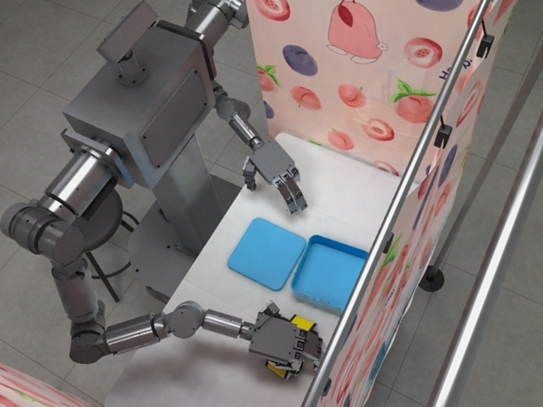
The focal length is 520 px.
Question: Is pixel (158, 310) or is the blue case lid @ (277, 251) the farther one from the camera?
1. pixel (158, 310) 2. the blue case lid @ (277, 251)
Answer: 1

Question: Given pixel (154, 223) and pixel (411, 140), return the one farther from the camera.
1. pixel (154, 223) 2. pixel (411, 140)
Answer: 1

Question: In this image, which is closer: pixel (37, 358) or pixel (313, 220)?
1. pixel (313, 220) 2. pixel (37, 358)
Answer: 1

